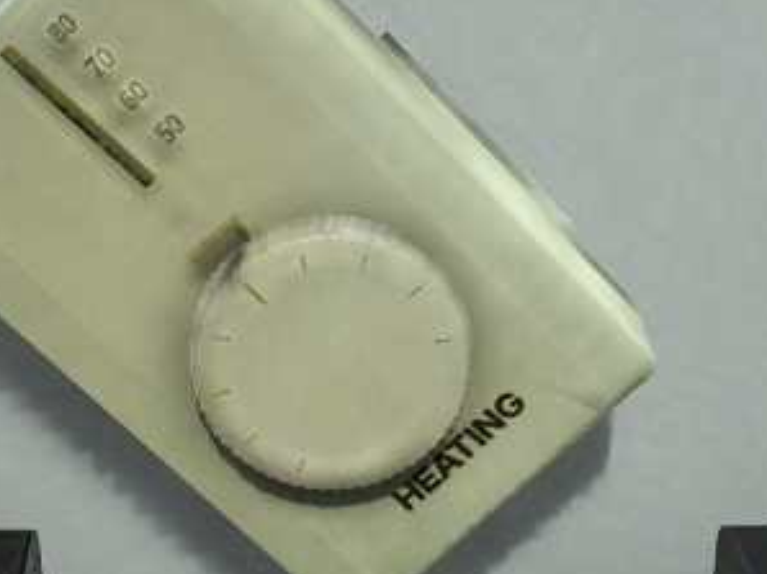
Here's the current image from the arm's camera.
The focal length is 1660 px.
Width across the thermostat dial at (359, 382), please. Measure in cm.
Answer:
4.3
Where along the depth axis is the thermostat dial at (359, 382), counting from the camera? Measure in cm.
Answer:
25.7
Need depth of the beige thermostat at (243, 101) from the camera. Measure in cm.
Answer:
24.9
